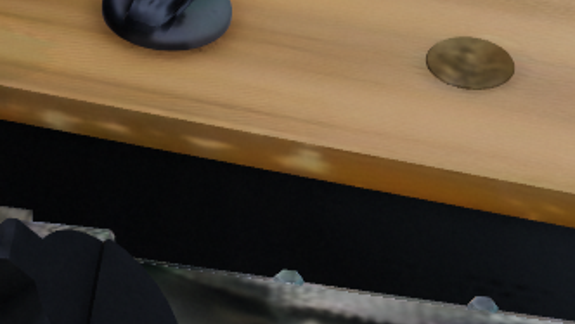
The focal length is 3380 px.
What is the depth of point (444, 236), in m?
1.89
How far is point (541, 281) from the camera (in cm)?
189.5
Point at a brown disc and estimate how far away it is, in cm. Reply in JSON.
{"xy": [497, 64], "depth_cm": 191.8}
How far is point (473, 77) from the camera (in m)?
1.91
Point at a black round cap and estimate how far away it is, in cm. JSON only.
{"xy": [198, 4], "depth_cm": 191.1}
